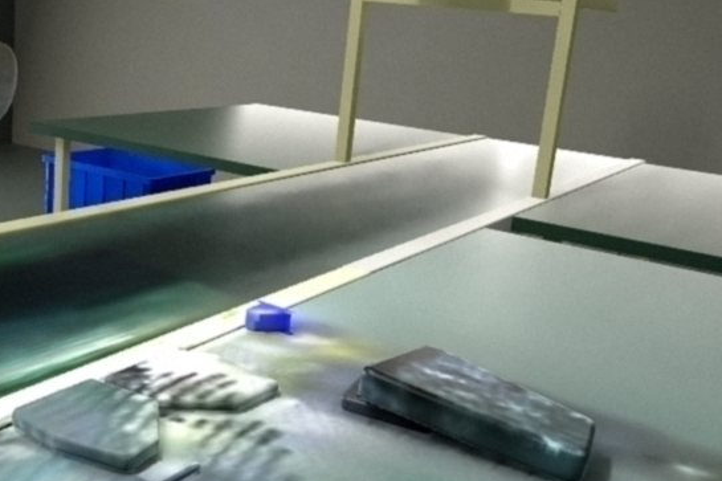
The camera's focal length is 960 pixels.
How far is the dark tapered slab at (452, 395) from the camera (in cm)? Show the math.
Physical span ≈ 19.6 cm
Edges: (375, 363), (589, 454)
Apparent span = sqrt((589 - 375)^2 + (454 - 363)^2) = 233 px
Distance from the camera = focal length * physical span / apparent span = 960 * 19.6 / 233 = 80.8 cm
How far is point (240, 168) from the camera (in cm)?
219.4
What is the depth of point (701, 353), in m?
1.145
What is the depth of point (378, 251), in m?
1.511
